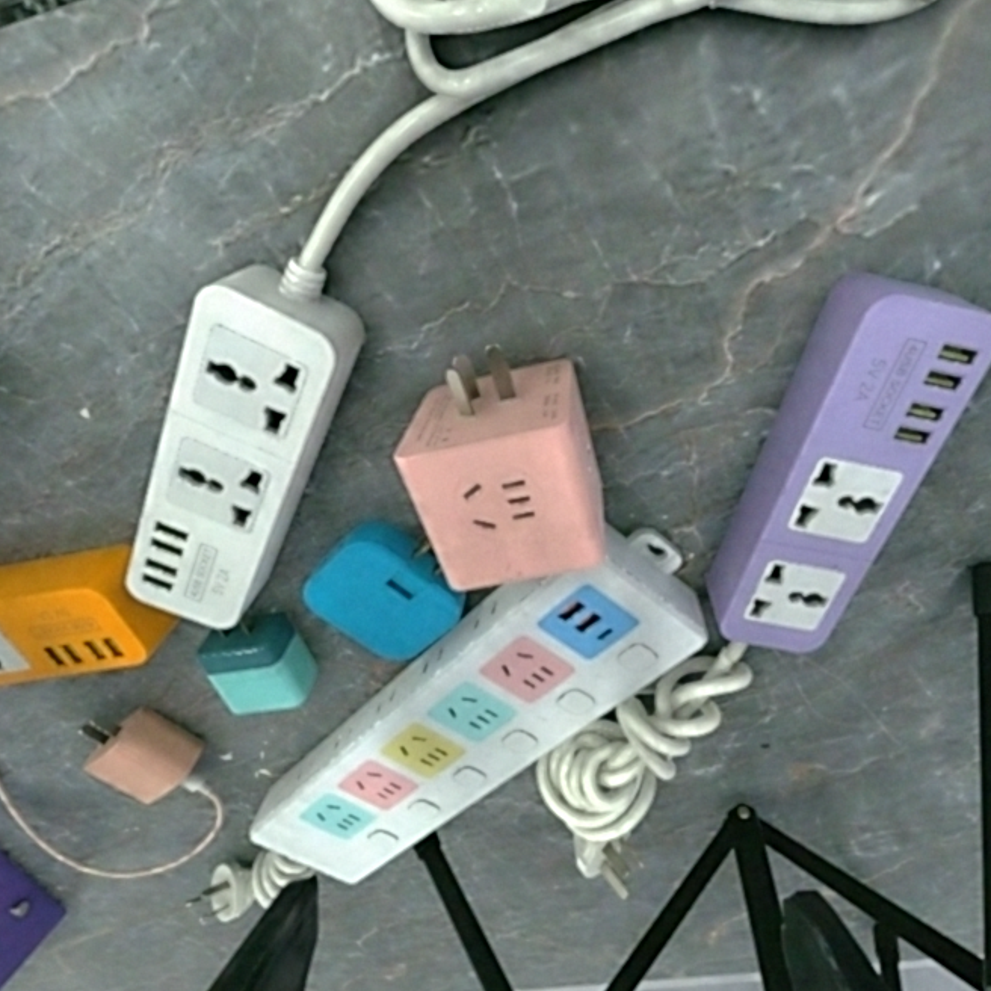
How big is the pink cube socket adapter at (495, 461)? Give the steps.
Real size ≈ 7.8 cm
Endpoints: (473, 371), (524, 579)
Apparent size = √((524 − 473)² + (579 − 371)²) = 214 px
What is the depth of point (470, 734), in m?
0.302
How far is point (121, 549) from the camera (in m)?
0.283
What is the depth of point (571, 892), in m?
0.433
